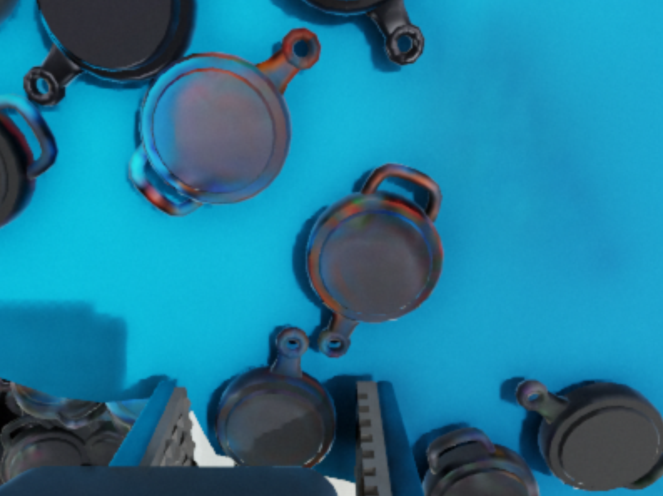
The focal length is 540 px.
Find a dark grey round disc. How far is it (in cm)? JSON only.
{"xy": [298, 425], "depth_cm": 11.2}
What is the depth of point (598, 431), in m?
0.112
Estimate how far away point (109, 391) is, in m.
0.118
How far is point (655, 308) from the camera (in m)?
0.111
